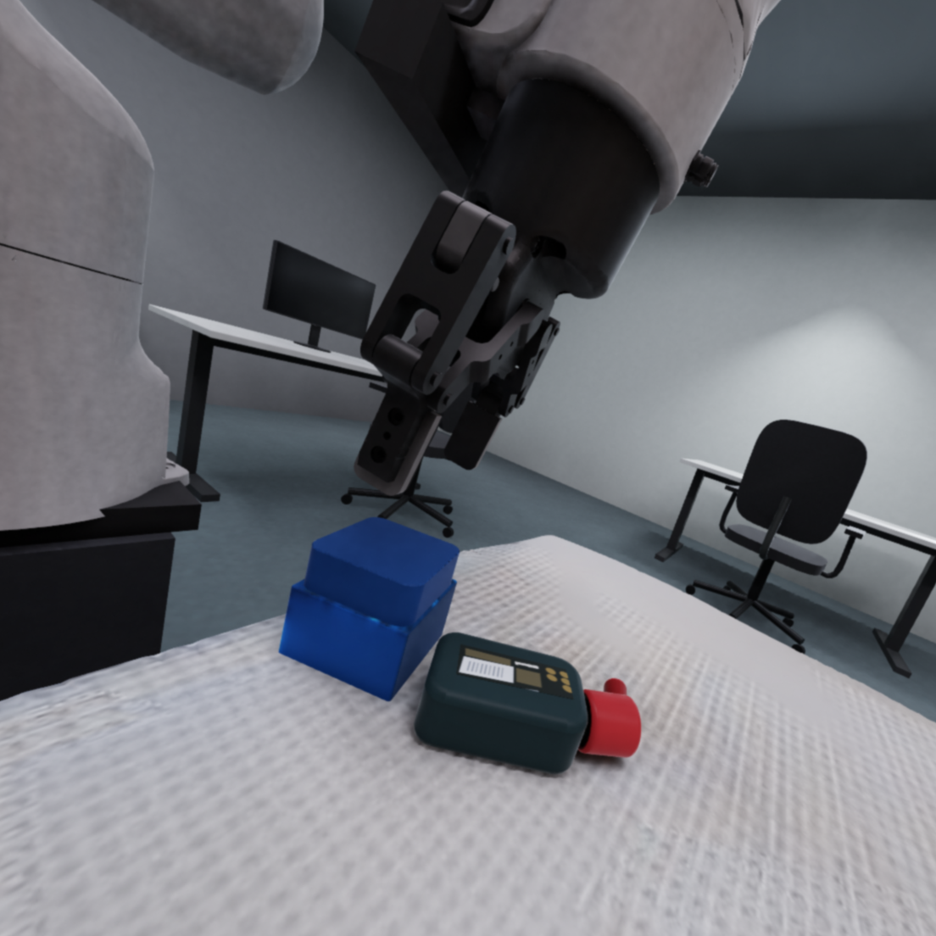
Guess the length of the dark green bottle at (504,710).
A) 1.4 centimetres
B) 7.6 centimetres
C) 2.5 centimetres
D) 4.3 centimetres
B
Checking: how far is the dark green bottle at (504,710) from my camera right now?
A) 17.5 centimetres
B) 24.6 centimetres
A
